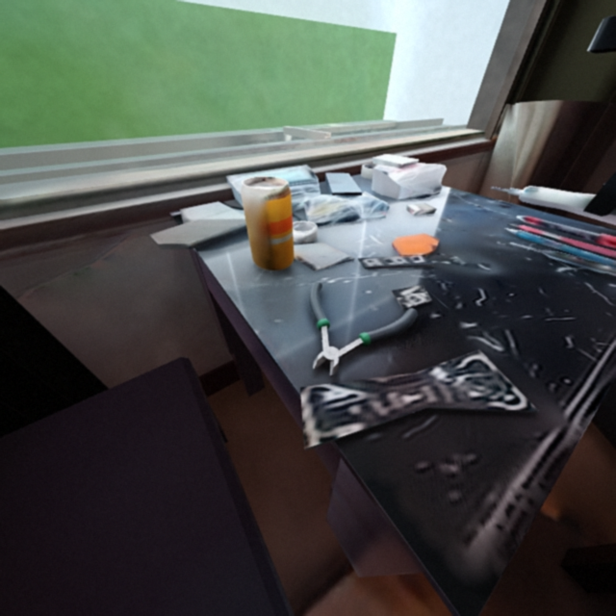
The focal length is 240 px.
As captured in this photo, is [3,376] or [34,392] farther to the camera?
[34,392]

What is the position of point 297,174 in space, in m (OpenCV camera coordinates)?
(-0.023, -0.300, 0.545)

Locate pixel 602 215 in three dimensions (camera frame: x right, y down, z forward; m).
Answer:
(0.426, -0.134, 0.350)

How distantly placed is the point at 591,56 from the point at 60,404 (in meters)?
1.772

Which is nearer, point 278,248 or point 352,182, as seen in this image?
point 278,248

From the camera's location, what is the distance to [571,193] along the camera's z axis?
1.226 ft

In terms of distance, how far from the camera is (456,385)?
0.176 meters

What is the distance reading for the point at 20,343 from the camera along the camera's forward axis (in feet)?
1.331

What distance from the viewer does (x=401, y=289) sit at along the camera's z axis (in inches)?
10.41

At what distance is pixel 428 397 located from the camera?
0.556 ft

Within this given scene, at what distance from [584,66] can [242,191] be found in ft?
4.223

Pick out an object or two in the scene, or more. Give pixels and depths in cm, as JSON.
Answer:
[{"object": "electric screwdriver", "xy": [539, 192], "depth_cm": 39.6}, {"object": "flat rectangular block", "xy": [337, 184], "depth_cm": 50.4}, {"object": "yellow can", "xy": [268, 245], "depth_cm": 27.1}, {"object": "white plastic package", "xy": [415, 179], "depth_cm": 48.7}]

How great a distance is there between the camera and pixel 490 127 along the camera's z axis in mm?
940

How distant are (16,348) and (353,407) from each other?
563 mm

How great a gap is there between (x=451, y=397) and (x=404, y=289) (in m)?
0.127

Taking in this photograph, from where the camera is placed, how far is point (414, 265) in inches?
11.79

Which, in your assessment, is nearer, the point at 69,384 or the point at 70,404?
the point at 69,384

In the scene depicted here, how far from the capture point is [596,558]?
18.14 inches
